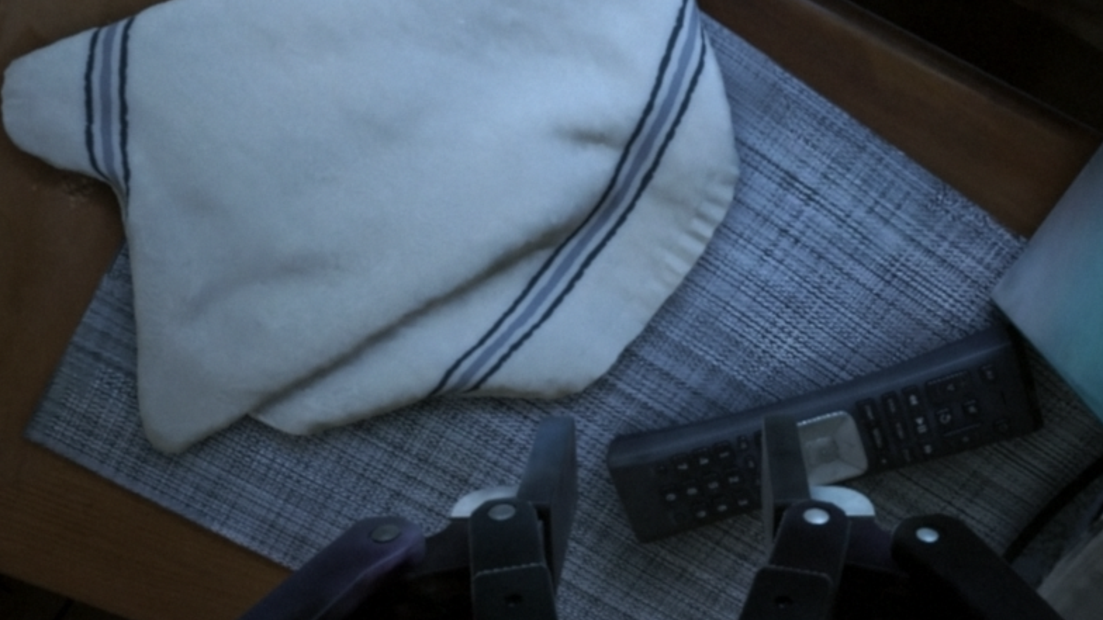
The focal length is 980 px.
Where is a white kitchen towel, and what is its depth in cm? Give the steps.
Location: (564, 35)
Opposite edges: (129, 257), (727, 102)
Span in pixels = sqrt((727 - 129)**2 + (257 - 102)**2) = 618 px
Physical span ~ 25.7 cm
Depth = focal length * physical span / span in pixels = 980 * 25.7 / 618 = 40.8 cm
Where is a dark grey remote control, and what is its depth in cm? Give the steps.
Location: (905, 430)
Opposite edges: (620, 501), (1032, 373)
Span in pixels = sqrt((1032 - 620)**2 + (501 - 373)**2) = 431 px
Physical span ~ 18.7 cm
Depth = focal length * physical span / span in pixels = 980 * 18.7 / 431 = 42.5 cm
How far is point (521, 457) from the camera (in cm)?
45.5
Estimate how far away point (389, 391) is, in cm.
43.2
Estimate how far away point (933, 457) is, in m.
0.429
